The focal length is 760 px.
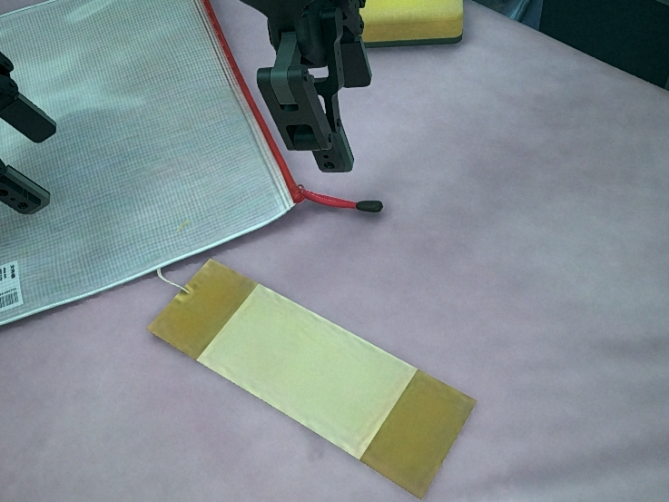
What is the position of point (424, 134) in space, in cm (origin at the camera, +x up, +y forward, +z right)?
(9.0, 59.2, 7.0)

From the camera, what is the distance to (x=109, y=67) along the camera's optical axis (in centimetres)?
66.3

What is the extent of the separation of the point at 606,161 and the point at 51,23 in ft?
1.66

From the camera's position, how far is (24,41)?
69.5cm

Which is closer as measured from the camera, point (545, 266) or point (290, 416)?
point (290, 416)

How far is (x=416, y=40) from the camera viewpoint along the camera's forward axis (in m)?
0.64

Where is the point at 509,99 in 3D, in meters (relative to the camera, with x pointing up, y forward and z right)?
(0.120, 0.605, 0.139)

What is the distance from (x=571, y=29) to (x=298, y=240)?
388mm

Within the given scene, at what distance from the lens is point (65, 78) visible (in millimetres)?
661

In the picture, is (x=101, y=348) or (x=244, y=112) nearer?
(x=101, y=348)

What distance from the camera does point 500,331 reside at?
48.8 cm

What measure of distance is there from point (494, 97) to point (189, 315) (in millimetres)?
295

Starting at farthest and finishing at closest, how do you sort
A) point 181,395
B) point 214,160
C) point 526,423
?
point 214,160
point 181,395
point 526,423

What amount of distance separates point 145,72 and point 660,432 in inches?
19.02

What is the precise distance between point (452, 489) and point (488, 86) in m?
0.33

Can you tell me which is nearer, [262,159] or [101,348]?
[101,348]

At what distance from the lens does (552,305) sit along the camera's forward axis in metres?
0.49

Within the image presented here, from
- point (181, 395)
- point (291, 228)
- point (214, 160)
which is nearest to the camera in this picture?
point (181, 395)

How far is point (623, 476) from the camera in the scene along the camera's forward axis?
0.43m

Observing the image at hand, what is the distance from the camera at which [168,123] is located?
616 millimetres

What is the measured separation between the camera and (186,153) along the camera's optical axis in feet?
1.96

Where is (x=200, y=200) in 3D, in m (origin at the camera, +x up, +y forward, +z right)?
(0.038, 0.569, -0.101)

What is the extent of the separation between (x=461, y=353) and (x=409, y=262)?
0.252 ft
